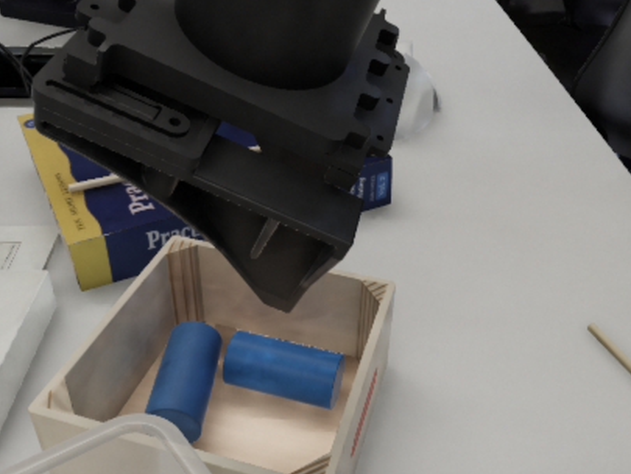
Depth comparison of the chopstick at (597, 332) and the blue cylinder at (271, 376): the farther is the chopstick.
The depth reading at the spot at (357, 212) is 20.6 cm.
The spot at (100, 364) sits 32.4 cm from the camera.
